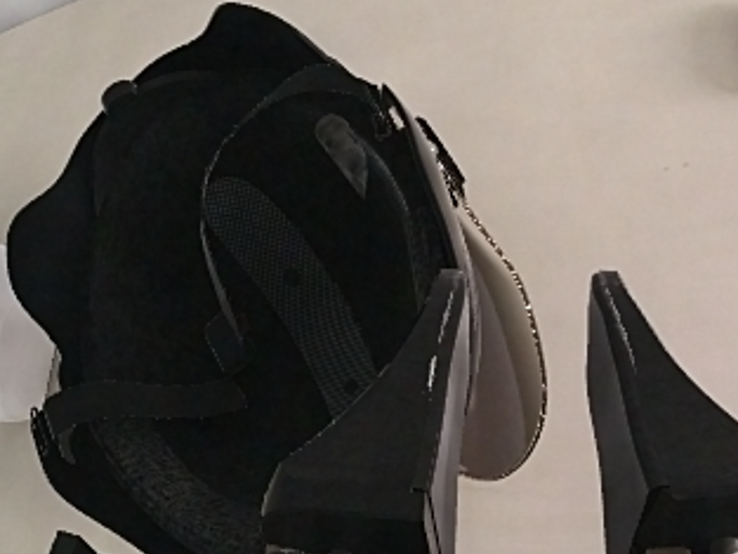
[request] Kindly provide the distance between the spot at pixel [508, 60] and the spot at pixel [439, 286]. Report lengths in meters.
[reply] Estimated: 0.307 meters.
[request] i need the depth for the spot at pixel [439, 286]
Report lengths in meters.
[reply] Its depth is about 0.132 meters.
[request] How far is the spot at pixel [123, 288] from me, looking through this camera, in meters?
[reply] Roughly 0.343 meters from the viewpoint.
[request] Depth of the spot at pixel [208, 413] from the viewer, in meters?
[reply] Close to 0.320 meters.
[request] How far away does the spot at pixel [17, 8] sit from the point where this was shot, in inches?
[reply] The camera is 25.0 inches from the spot at pixel [17, 8].
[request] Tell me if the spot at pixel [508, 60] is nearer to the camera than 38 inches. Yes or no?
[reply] Yes
